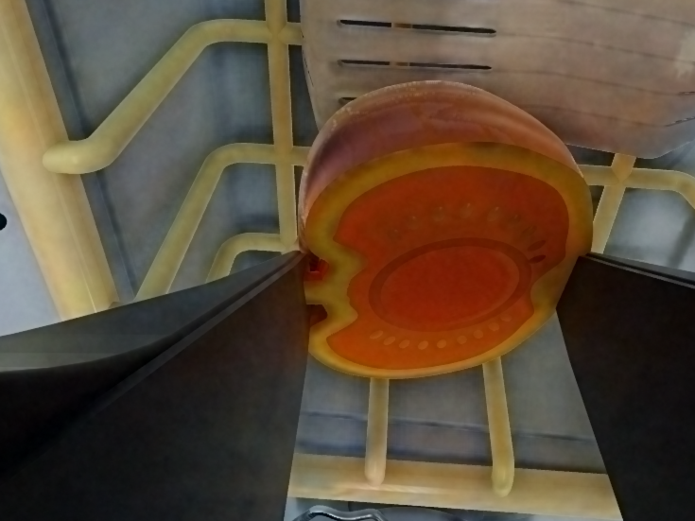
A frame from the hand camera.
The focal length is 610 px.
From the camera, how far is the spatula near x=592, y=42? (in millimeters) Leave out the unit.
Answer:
95
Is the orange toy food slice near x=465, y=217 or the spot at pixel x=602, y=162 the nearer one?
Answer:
orange toy food slice near x=465, y=217
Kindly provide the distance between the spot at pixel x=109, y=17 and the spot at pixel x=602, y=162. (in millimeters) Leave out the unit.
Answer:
107
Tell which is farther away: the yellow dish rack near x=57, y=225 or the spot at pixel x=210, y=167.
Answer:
spot at pixel x=210, y=167
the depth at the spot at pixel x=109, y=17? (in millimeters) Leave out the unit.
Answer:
91
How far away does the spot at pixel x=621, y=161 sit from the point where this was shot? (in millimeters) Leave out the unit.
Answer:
128
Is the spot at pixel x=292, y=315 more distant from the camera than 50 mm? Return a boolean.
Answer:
true
